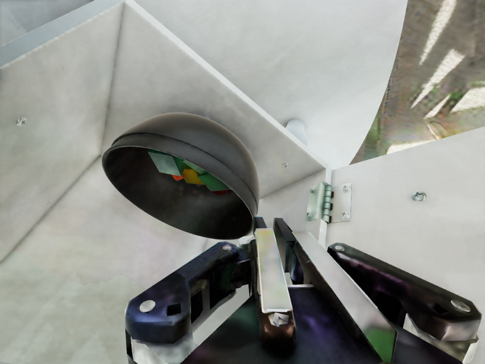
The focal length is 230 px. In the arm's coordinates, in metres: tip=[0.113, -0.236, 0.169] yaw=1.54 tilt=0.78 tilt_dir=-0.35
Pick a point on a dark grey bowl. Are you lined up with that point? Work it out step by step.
Dark grey bowl: pixel (209, 214)
Going straight down, the gripper lands at: (302, 95)
Error right in the image ≈ -0.077 m
Error up in the image ≈ -0.130 m
Image right, in the arm's axes = (cos(yaw), sin(yaw)) = (cos(1.54), sin(1.54)) = (0.031, 1.000)
Image up, in the arm's axes = (-sin(yaw), cos(yaw)) = (-1.000, 0.031)
Move = error right * image right + error up * image up = -0.077 * (0.031, 1.000) + (-0.130) * (-1.000, 0.031) = (0.128, -0.081) m
Goal = tip + move = (0.113, -0.236) + (0.128, -0.081) = (0.241, -0.317) m
Distance to move = sqrt(0.128^2 + (-0.081)^2) = 0.151 m
Lined up (within 0.02 m)? 0.151 >= 0.02, so no
